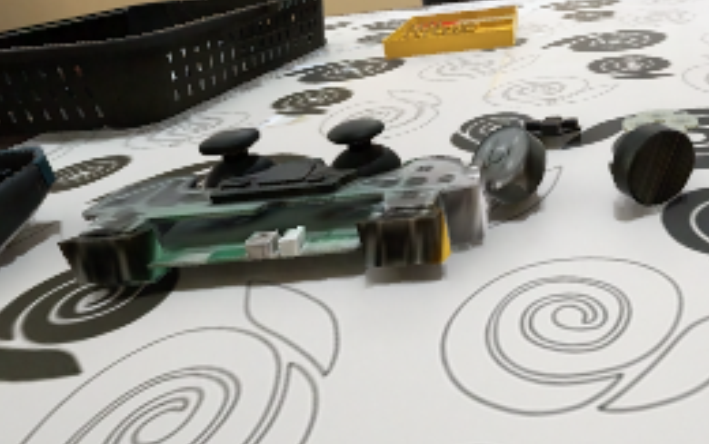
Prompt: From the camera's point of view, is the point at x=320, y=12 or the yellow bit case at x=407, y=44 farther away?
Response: The point at x=320, y=12.

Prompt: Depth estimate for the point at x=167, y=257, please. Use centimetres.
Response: About 20.2 cm.

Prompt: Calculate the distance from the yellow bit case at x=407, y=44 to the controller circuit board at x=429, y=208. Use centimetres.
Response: About 31.3 cm.

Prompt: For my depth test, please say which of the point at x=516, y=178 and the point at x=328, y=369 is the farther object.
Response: The point at x=516, y=178.

